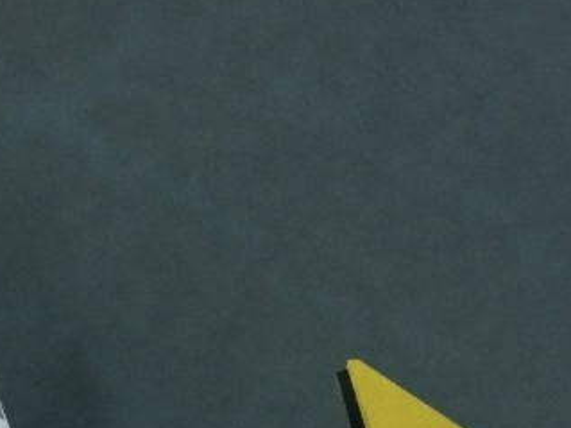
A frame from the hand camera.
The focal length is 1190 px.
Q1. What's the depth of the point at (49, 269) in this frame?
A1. 25.6 cm

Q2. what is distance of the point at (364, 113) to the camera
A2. 25.5 cm

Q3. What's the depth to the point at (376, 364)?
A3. 26.8 cm

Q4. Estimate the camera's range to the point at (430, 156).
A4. 25.8 cm

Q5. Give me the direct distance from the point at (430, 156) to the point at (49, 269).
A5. 8.5 cm

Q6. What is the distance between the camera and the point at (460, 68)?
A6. 25.4 cm

